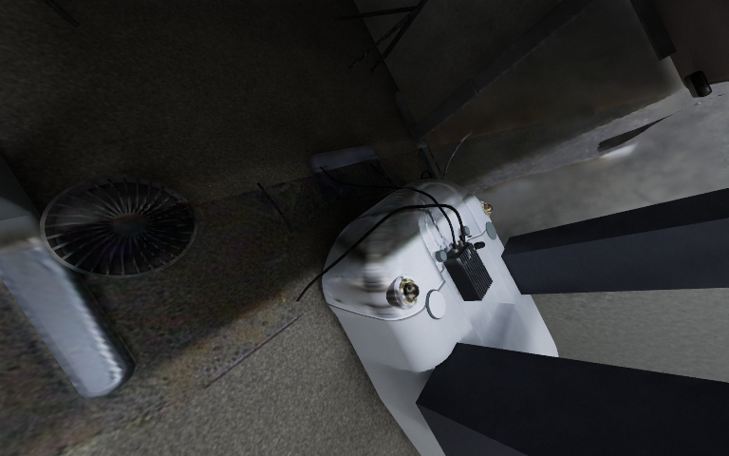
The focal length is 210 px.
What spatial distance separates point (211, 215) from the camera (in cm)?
55.4

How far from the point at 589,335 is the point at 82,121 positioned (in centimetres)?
205.1

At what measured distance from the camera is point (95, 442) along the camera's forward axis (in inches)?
14.29

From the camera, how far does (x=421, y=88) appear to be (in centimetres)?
121.3

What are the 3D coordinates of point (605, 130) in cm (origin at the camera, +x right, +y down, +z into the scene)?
(92.0, -37.2, 80.9)

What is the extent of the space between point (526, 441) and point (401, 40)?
160.8 cm

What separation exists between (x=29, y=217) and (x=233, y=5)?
90.9 cm

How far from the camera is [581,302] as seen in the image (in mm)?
1065

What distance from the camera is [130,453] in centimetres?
38.0

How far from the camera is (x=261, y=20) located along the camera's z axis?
837 millimetres

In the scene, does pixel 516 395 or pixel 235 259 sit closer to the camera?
pixel 516 395

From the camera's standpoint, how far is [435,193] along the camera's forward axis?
0.552m

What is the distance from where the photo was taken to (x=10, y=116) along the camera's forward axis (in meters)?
0.410

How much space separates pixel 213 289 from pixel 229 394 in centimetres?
23.8

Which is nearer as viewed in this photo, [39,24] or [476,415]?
[476,415]

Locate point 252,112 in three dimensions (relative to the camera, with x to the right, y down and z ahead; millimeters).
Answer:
(-373, -383, 702)

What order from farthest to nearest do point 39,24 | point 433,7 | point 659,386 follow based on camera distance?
point 433,7, point 39,24, point 659,386

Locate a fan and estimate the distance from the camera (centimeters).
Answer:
[135, 245], 42.8 centimeters
